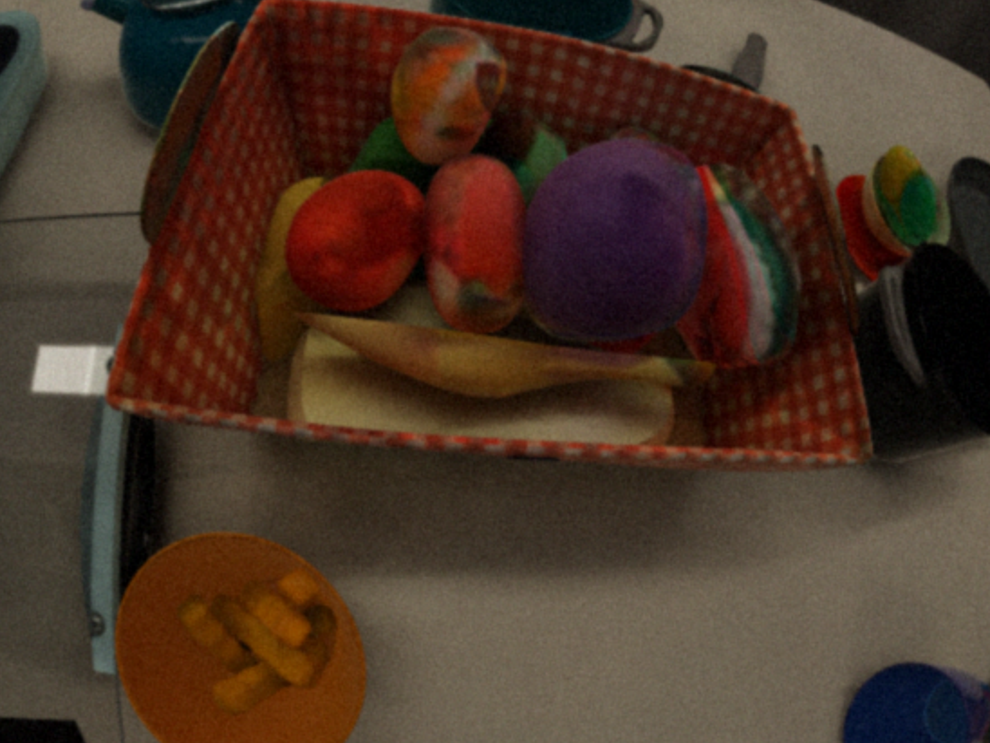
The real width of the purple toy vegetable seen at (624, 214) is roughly 0.06 meters.
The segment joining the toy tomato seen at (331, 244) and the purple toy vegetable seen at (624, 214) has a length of 0.10 meters.
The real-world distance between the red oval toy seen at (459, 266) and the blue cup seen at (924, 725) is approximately 0.38 meters.
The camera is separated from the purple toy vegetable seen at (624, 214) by 0.17 meters.
